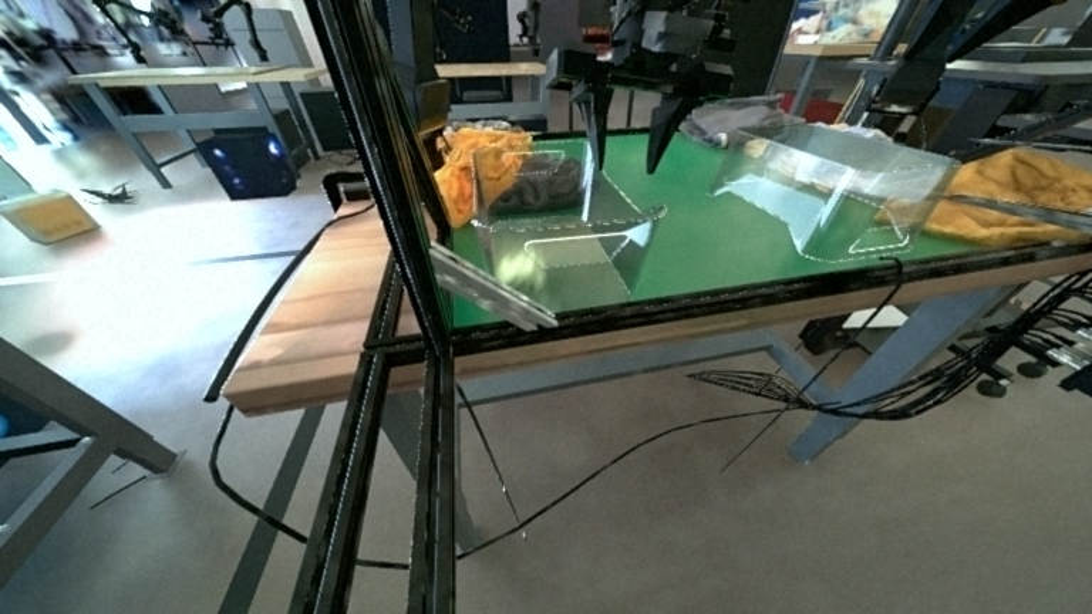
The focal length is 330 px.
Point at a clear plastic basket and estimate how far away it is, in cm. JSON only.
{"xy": [523, 222], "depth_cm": 49.1}
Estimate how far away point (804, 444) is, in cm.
101.9
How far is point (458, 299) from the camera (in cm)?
35.5
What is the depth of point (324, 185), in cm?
56.1
